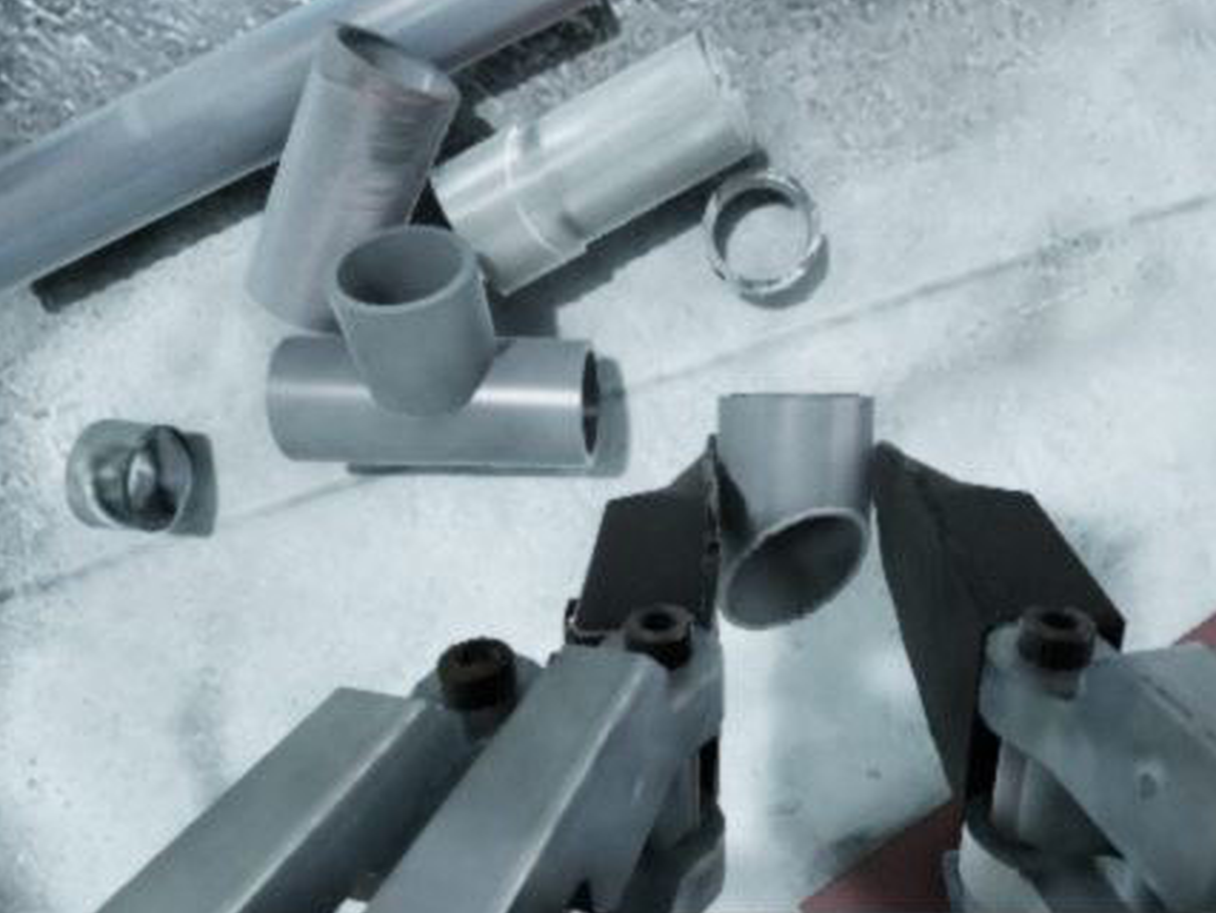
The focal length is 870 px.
Question: Longest visible extent of the grey pipe coupler?
Answer: 2.4 inches

Question: Tell me the distance from the viewpoint to the short grey straight pipe at pixel (x=381, y=129).
Answer: 6.1 inches

